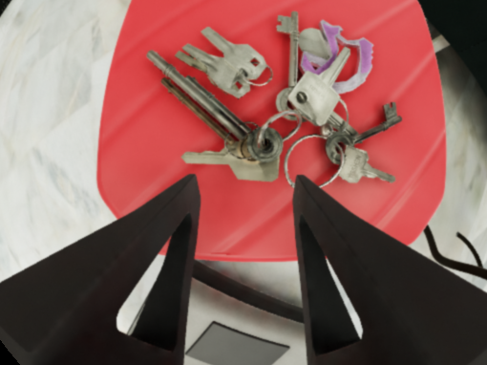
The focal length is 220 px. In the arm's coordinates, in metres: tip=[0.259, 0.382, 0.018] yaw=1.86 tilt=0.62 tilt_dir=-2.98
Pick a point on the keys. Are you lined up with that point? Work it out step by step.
Keys: at (255, 153)
Where the gripper would land if lowered straight down: (242, 179)
Error right in the picture ~ 0.006 m
Error up in the picture ~ 0.014 m
Picture right, in the arm's axes = (cos(yaw), sin(yaw)) = (cos(1.86), sin(1.86)) = (-0.285, 0.958)
Picture up, in the arm's axes = (-sin(yaw), cos(yaw)) = (-0.958, -0.285)
Move = error right * picture right + error up * picture up = 0.006 * (-0.285, 0.958) + 0.014 * (-0.958, -0.285) = (-0.015, 0.002) m
New position = tip + move = (0.259, 0.382) + (-0.015, 0.002) = (0.244, 0.384) m
Distance to move = sqrt((-0.015)**2 + 0.002**2) = 0.015 m
Lined up (within 0.02 m)? 0.015 < 0.02, so yes
